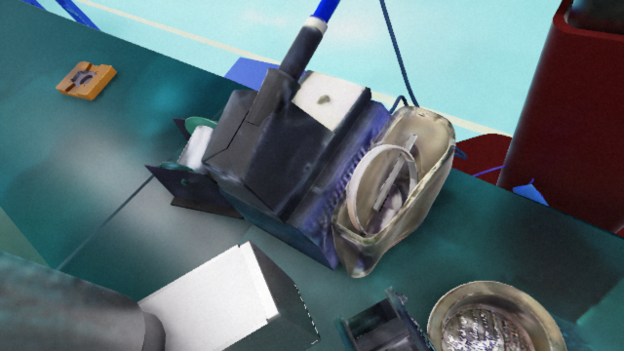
Of the black soldering iron stand seen at (279, 140) and the surface at (82, 233), the one farther from the camera is the surface at (82, 233).
The surface at (165, 129) sits deeper in the scene than the white ring seen at (356, 174), by 250 millimeters.
The distance between the camera and the round brown bowl seen at (537, 325) comes out to 261 millimeters.
The camera is separated from the grey stick seen at (398, 164) by 336 millimeters.
The blue cord seen at (394, 43) has a depth from the camera of 370 millimeters.
Along the camera's viewing axis, the surface at (613, 172) is 339 millimeters out.
